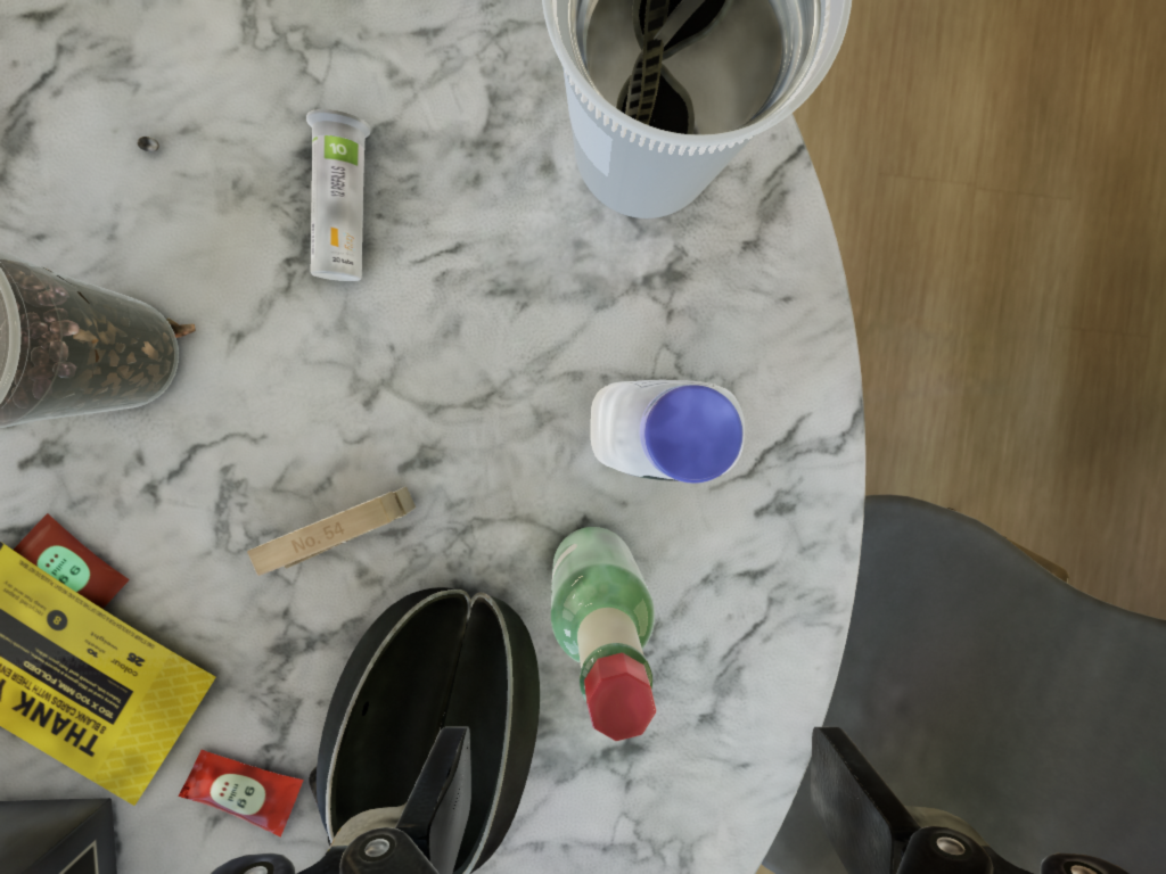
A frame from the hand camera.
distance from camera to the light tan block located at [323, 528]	312 millimetres
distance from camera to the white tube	321 millimetres
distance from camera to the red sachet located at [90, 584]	352 millimetres
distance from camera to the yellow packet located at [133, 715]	358 millimetres
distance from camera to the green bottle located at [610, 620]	236 millimetres
